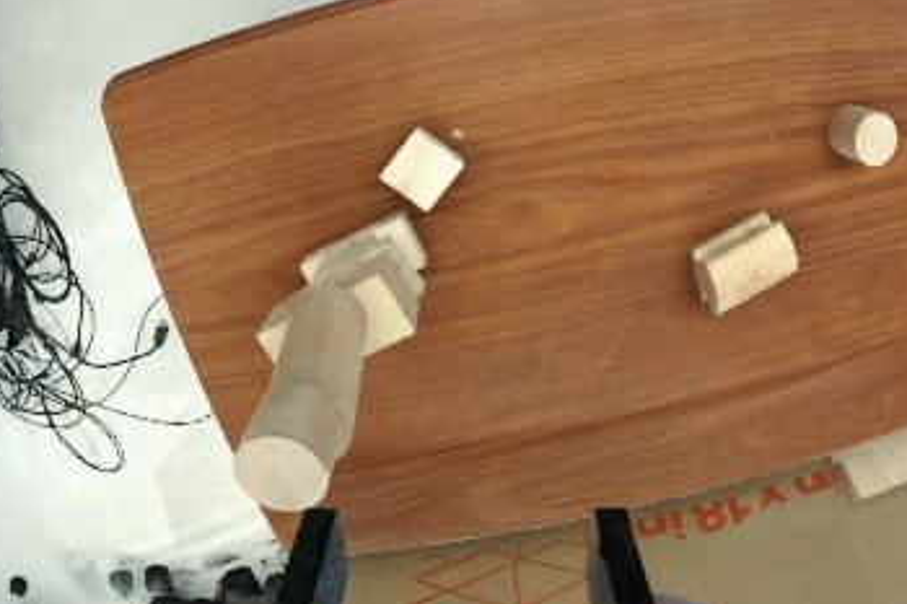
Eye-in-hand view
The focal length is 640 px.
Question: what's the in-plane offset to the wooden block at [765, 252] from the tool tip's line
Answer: right: 15.0 cm, up: 0.6 cm

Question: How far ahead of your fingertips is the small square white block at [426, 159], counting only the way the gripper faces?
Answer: about 19.3 cm

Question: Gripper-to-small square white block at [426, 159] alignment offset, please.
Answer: left: 2.2 cm, up: 4.9 cm

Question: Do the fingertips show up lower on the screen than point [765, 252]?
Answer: yes

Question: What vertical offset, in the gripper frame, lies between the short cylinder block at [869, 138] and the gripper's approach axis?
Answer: up: 6.9 cm

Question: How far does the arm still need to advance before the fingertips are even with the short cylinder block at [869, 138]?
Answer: about 18.2 cm

